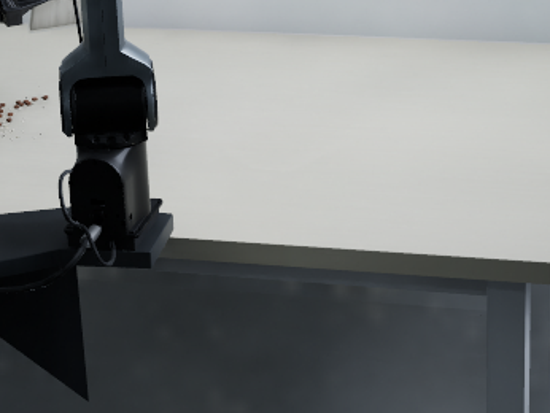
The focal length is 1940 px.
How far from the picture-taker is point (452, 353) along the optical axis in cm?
281.4

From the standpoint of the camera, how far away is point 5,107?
2.45 m

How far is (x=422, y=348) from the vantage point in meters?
2.82

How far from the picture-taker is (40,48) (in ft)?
8.75

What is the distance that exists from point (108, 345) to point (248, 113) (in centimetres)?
68.3

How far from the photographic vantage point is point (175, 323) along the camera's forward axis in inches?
114.50

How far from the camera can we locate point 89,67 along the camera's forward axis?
191.9cm

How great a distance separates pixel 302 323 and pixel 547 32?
0.58m

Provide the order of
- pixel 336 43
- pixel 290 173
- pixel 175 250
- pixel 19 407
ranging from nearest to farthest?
pixel 175 250, pixel 290 173, pixel 336 43, pixel 19 407

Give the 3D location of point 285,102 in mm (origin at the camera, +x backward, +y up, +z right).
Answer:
(-2427, 130, 13)

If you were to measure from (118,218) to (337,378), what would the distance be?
99.5 cm

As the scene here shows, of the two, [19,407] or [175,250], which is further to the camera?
[19,407]

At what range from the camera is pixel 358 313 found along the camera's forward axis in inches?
111.27

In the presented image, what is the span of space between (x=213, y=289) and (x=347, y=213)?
2.635 ft

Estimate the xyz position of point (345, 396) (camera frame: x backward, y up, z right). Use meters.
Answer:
(-2.884, -0.280, 0.104)

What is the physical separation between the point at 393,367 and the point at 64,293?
86.2 centimetres

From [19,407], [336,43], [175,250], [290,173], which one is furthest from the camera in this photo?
[19,407]

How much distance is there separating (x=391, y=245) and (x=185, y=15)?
0.80m

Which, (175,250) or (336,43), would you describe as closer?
(175,250)

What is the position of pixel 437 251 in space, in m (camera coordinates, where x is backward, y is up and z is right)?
(-1.994, -0.046, 0.166)

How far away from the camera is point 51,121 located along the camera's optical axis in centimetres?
239.4

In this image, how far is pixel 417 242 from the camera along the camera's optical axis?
201.8 cm
